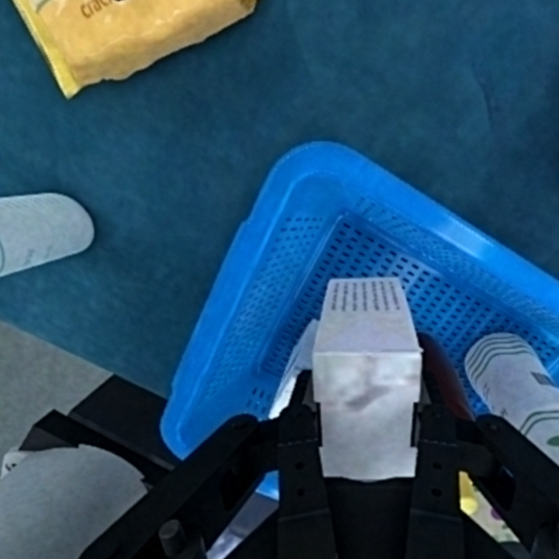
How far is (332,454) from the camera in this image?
0.437ft

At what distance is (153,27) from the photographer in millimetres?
264

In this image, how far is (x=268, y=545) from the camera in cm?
7.7

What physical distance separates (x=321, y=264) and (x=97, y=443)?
339mm

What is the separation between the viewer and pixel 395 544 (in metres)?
0.070

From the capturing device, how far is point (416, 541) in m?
0.062

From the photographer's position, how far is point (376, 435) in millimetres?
126

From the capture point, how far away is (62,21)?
276 mm

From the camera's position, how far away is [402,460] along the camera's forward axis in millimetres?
127

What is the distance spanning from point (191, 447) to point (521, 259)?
0.281m

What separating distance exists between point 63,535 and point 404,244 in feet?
1.367

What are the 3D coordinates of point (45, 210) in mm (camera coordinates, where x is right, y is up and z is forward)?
(-160, 42, 328)

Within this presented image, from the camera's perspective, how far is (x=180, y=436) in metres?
0.286

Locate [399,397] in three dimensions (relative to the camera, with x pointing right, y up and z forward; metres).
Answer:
(0.048, -0.046, 0.119)

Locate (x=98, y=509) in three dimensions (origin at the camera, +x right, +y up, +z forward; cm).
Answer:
(-17.2, -24.6, 38.7)

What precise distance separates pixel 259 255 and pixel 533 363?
0.237 meters
